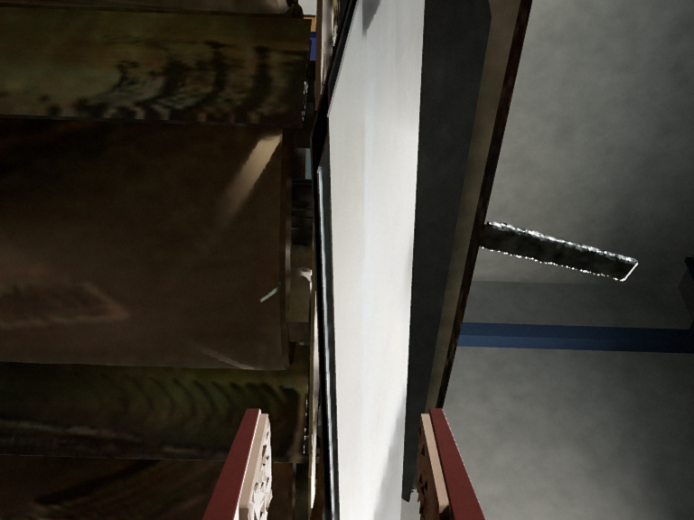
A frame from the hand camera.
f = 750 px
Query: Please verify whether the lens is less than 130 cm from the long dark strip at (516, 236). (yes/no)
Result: yes
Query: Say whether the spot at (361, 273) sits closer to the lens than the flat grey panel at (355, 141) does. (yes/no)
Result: no
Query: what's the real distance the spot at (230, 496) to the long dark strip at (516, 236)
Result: That's roughly 43.7 cm.
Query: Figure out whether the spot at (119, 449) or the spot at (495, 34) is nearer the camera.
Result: It's the spot at (495, 34).
